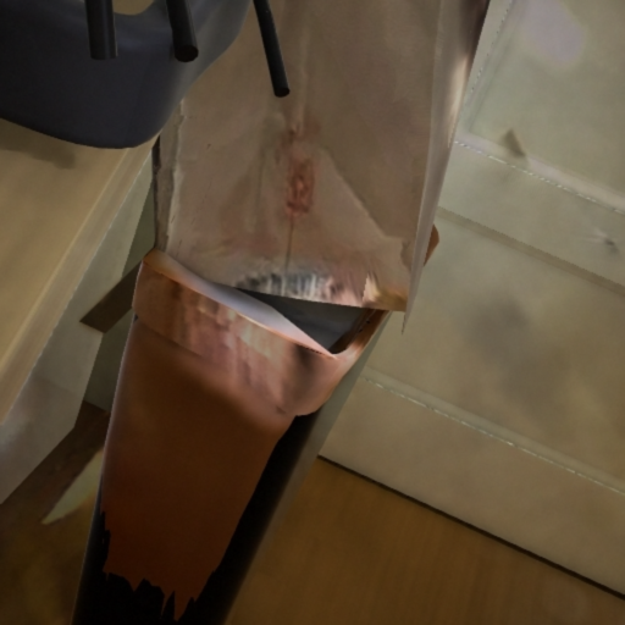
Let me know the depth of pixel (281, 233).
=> 3.0 ft
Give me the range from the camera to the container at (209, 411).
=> 3.2 ft
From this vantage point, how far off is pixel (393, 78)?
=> 2.9 ft
